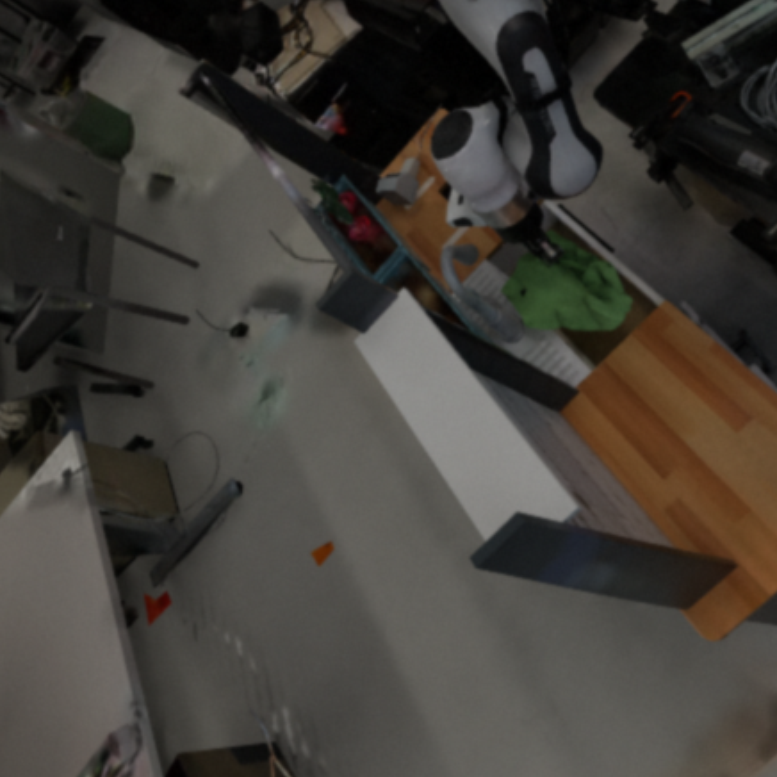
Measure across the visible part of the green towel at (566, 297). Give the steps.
Physical size ≈ 14.1 cm
Opposite edges: (549, 329), (591, 253)
Apparent size = √((591 - 549)² + (329 - 253)²) = 87 px
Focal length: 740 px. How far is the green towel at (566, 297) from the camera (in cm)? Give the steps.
Depth = focal length · physical size / apparent size = 740 · 14.1 / 87 = 119.9 cm
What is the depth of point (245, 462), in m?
2.488
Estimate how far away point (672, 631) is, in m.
1.519
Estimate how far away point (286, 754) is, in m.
1.986
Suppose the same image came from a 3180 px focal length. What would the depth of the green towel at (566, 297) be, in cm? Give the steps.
Depth = focal length · physical size / apparent size = 3180 · 14.1 / 87 = 515.4 cm
